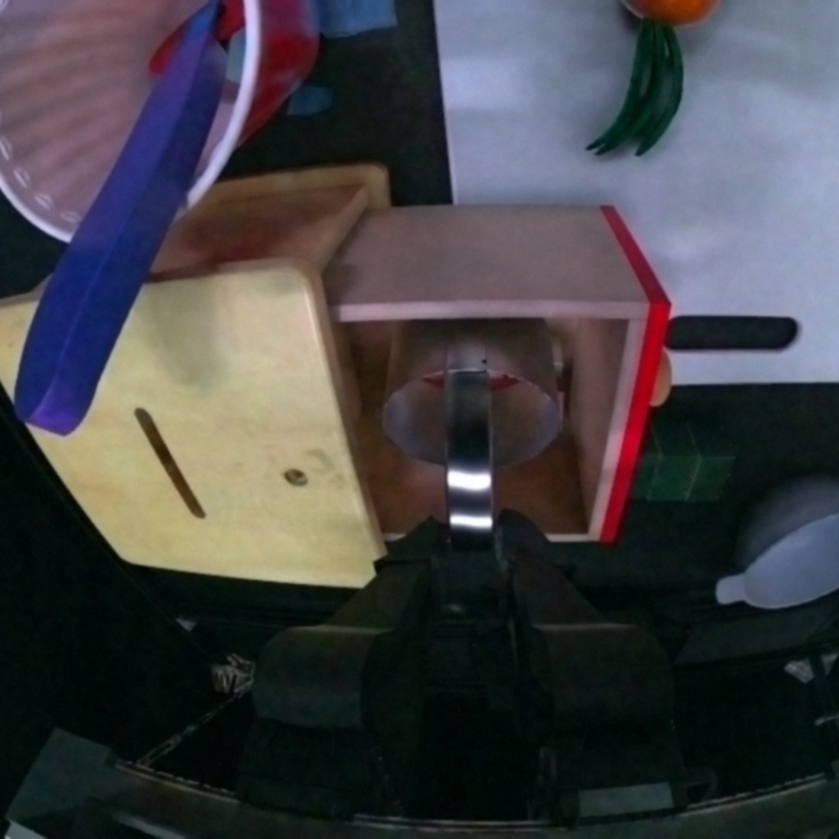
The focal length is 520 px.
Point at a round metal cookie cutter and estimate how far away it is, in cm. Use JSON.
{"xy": [411, 417], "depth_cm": 18.4}
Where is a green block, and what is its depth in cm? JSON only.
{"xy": [673, 453], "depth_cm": 26.8}
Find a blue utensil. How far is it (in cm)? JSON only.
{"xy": [88, 289], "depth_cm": 8.3}
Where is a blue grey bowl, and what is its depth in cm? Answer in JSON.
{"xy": [828, 516], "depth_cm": 28.1}
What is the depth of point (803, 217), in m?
0.206
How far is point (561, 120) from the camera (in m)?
0.186
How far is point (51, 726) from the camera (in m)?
0.273
